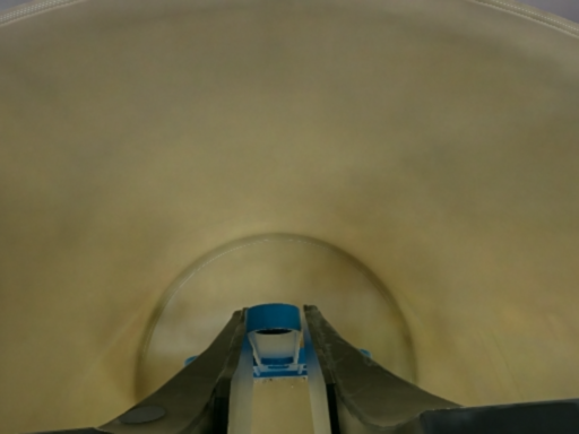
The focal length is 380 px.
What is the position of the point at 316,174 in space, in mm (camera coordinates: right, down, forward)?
(11, -18, 159)

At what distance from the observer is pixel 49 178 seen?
0.10m

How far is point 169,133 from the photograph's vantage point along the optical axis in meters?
0.11

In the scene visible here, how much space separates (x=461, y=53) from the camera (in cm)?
7.6

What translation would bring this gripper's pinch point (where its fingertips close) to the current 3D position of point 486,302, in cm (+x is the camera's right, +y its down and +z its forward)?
(9.5, 0.8, 3.5)

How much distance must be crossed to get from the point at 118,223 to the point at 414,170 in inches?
4.43

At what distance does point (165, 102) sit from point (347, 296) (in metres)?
0.23

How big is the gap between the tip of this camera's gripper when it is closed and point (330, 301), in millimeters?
162

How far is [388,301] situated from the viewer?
0.962 feet

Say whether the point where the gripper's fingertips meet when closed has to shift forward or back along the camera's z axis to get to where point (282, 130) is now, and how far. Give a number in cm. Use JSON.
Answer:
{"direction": "back", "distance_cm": 1.9}

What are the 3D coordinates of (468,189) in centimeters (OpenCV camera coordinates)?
(5.8, -0.9, 12.4)

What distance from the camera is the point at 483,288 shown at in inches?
6.67

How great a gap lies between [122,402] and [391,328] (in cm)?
19.5

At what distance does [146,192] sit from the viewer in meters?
0.14

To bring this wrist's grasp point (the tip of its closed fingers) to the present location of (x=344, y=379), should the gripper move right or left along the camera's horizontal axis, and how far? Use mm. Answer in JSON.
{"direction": "right", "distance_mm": 18}

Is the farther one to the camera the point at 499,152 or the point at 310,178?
the point at 310,178

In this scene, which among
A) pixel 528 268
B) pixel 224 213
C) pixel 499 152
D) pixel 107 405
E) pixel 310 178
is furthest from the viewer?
pixel 107 405

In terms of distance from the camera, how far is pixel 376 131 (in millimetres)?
114

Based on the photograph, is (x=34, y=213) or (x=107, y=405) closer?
(x=34, y=213)

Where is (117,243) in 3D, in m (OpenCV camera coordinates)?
(-0.074, 0.011, 0.164)

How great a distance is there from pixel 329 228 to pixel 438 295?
77mm

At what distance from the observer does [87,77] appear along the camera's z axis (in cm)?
7.7

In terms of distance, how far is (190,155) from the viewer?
0.415 feet

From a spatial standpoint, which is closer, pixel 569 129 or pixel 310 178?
pixel 569 129

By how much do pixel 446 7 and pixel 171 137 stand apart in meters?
0.08

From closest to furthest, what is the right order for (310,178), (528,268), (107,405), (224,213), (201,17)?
(201,17) < (528,268) < (310,178) < (224,213) < (107,405)

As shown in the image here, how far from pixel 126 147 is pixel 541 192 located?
0.378 feet
